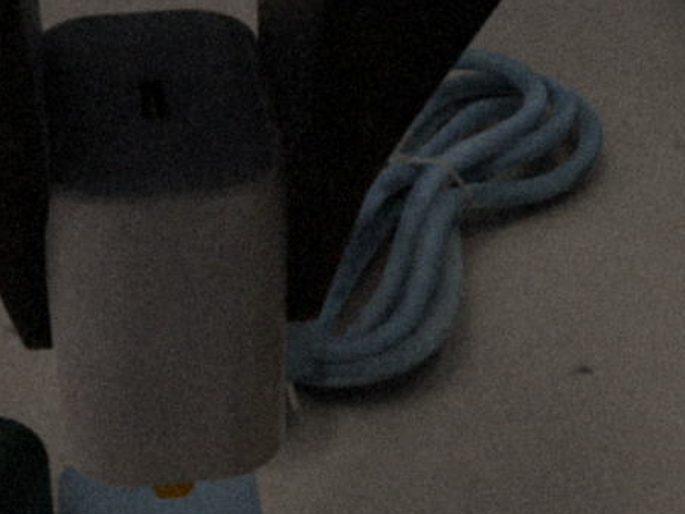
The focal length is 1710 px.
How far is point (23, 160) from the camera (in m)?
0.18
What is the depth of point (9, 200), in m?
0.18
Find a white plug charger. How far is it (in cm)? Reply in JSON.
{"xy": [124, 182], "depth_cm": 18.5}
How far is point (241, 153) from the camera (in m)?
0.19
